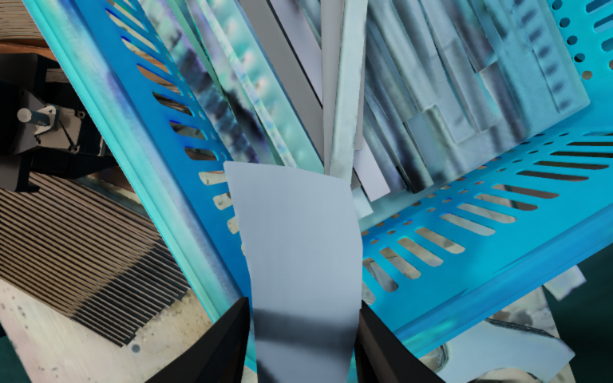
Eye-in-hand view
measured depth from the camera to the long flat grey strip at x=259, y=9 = 0.187 m
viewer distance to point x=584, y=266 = 1.370 m
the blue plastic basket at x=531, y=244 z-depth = 0.159 m
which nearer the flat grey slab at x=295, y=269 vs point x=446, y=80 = the flat grey slab at x=295, y=269
